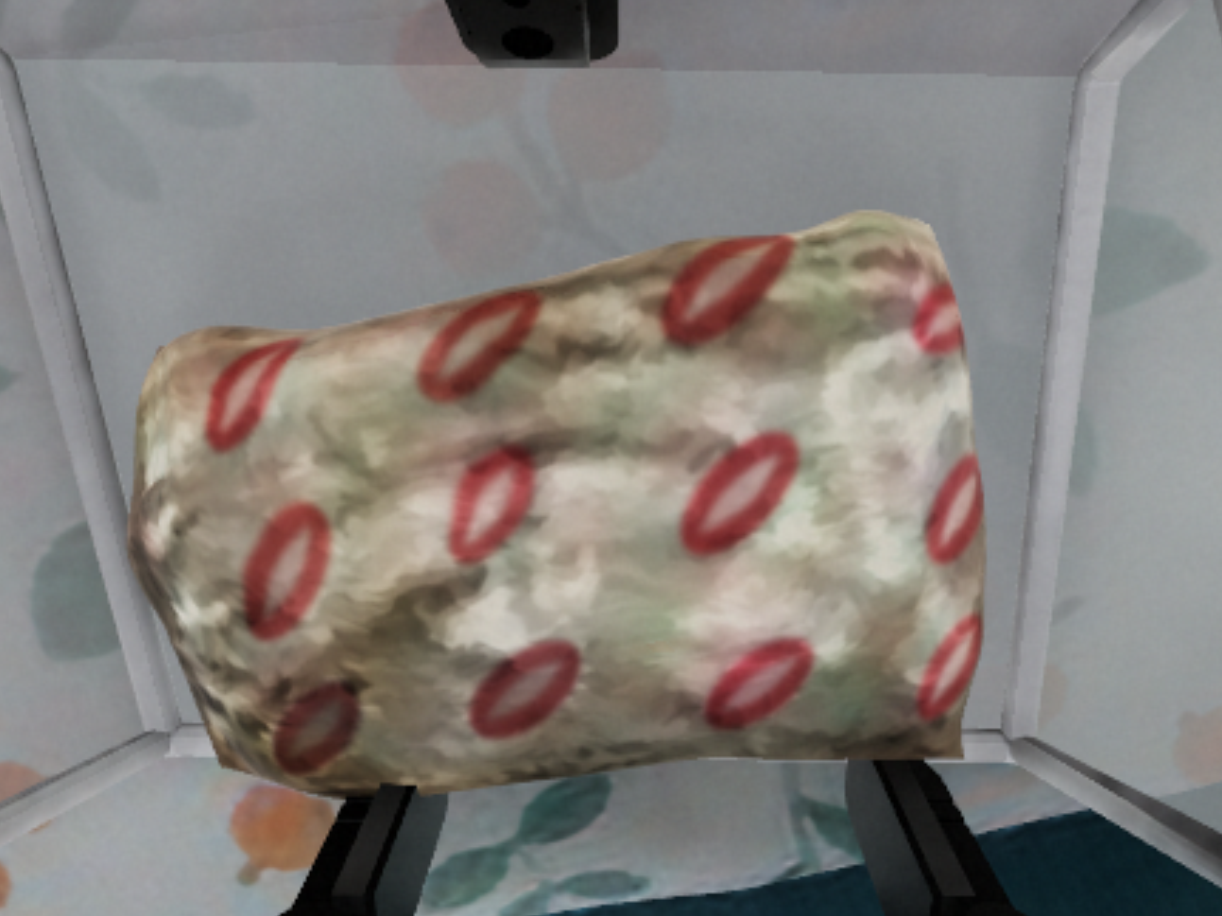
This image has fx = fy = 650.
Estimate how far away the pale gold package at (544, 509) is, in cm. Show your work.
Actual size ≈ 14.3 cm
Opposite edges: (128, 538), (980, 480)
Size in pixels = √((980 - 128)² + (538 - 480)²) = 854 px
Depth = focal length × actual size / size in pixels = 650 × 14.3 / 854 = 10.9 cm
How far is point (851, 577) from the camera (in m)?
0.105
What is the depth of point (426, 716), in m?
0.112
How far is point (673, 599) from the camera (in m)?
0.106
